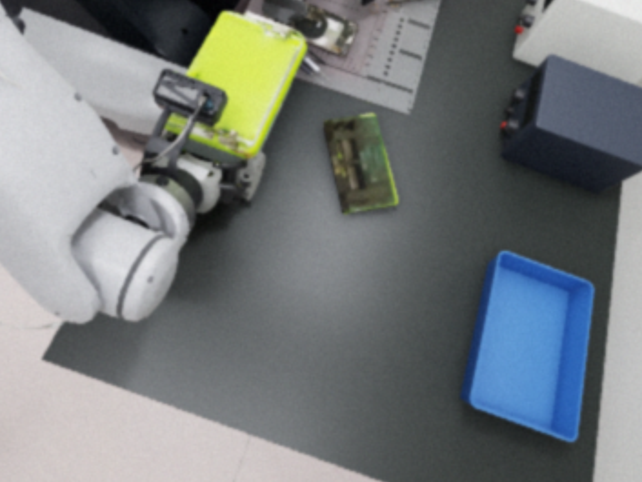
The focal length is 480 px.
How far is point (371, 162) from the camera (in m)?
0.660
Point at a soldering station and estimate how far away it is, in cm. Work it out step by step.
Pixel: (559, 128)
Opposite edges: (561, 179), (601, 72)
Size in the image = sqrt((601 - 561)**2 + (179 - 72)**2) = 114 px
Actual size ~ 15.8 cm
Depth = focal length * actual size / size in the image = 480 * 15.8 / 114 = 66.5 cm
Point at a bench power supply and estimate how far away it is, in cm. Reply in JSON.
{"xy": [599, 11], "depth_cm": 65.2}
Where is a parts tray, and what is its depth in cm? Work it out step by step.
Pixel: (530, 370)
Opposite edges: (517, 423), (549, 267)
Size in the image = sqrt((549 - 517)**2 + (423 - 267)**2) = 159 px
Actual size ~ 19.2 cm
Depth = focal length * actual size / size in the image = 480 * 19.2 / 159 = 58.0 cm
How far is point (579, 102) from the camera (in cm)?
63.6
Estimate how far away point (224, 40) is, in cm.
58.9
